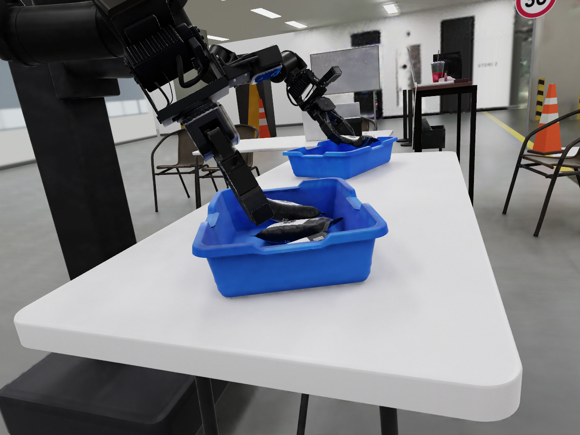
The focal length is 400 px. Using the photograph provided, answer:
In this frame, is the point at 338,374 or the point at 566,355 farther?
the point at 566,355

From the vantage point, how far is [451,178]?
100.1 cm

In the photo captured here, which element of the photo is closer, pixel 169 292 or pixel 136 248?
pixel 169 292

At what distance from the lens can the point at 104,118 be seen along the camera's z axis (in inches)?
45.54

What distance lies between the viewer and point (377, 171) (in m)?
1.17

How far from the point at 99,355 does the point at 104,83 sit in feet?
2.87

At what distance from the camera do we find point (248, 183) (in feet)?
1.51

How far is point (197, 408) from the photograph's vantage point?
1.15 meters

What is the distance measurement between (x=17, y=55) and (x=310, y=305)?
53.5cm

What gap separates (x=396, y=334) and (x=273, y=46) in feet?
1.20

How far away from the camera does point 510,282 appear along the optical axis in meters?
2.00

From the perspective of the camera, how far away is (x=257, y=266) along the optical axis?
48.4 centimetres

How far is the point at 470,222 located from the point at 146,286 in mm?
534

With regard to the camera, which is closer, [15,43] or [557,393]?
[15,43]

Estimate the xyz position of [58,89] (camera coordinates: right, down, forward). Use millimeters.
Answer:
(-576, -318, 1000)

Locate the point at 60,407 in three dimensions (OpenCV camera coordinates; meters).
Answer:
(-0.629, 0.519, 1.102)

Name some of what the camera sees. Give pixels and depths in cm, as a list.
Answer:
- black packet (315, 224): 62.4 cm

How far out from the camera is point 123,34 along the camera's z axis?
48.5 centimetres
